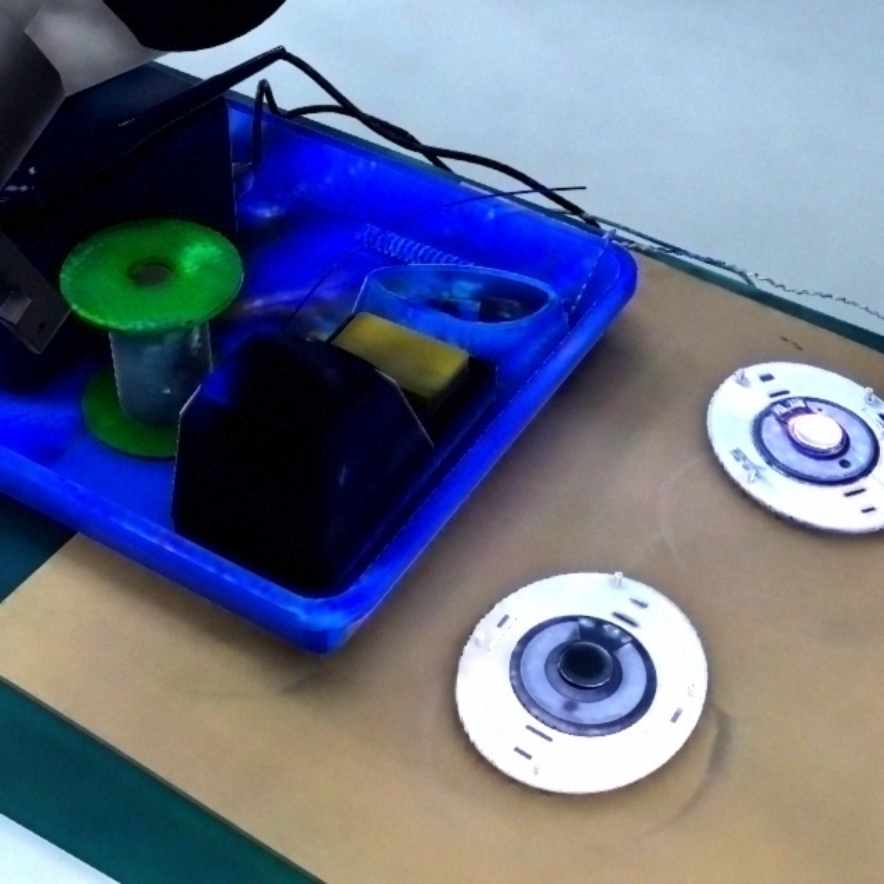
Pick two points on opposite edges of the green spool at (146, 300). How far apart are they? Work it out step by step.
Actual size ≈ 8.5 cm
Edges: (116, 452), (163, 218)
Size in the image = √((163 − 116)² + (452 − 218)²) = 239 px
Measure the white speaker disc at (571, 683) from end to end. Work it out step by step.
Actual size ≈ 8.0 cm
Edges: (455, 687), (706, 679)
Size in the image = √((706 − 455)² + (687 − 679)²) = 251 px
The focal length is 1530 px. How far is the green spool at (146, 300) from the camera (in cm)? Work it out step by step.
Distance from the camera = focal length × actual size ÷ size in the image = 1530 × 8.5 ÷ 239 = 54.4 cm
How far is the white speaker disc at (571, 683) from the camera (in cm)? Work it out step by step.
Distance from the camera = focal length × actual size ÷ size in the image = 1530 × 8.0 ÷ 251 = 48.8 cm
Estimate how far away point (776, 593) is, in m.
0.515
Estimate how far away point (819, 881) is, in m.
0.439
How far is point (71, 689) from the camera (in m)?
0.473
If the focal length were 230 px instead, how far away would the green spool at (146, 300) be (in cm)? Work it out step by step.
Distance from the camera = focal length × actual size ÷ size in the image = 230 × 8.5 ÷ 239 = 8.2 cm
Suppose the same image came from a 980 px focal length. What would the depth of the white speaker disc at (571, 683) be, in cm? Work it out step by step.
Distance from the camera = focal length × actual size ÷ size in the image = 980 × 8.0 ÷ 251 = 31.2 cm
